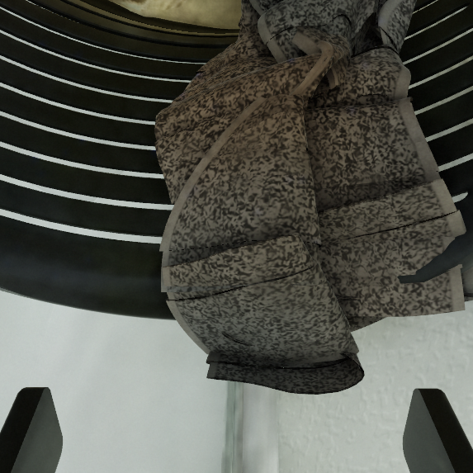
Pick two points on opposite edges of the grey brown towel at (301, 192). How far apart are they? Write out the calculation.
True span: about 16.9 cm
Opposite edges: (167, 221), (436, 163)
Span in the image = sqrt((436 - 167)^2 + (221 - 163)^2) = 275 px
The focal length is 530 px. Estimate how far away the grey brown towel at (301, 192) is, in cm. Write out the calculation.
Depth = focal length * true span / span in the image = 530 * 16.9 / 275 = 32.6 cm
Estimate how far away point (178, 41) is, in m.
0.487
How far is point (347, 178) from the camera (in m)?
0.334
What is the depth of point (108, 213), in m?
0.381
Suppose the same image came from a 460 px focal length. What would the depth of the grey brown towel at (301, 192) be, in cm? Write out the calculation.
Depth = focal length * true span / span in the image = 460 * 16.9 / 275 = 28.3 cm
